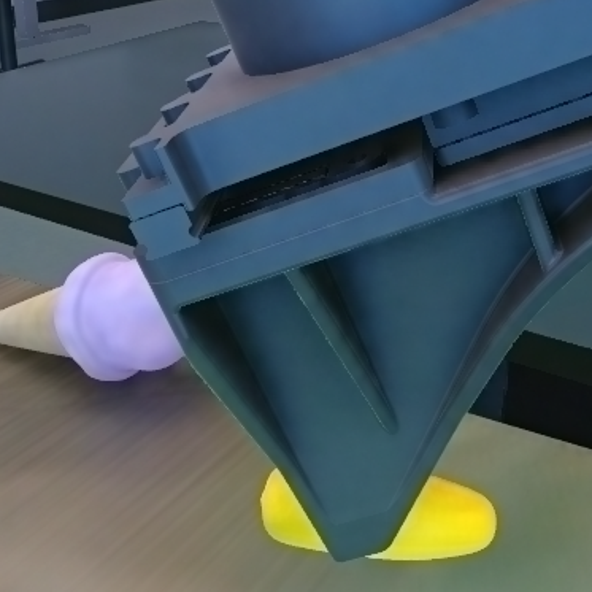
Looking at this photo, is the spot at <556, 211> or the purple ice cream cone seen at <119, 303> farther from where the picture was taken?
purple ice cream cone seen at <119, 303>
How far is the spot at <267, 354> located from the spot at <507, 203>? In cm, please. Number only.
5.2
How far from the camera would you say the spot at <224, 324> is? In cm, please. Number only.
18.3
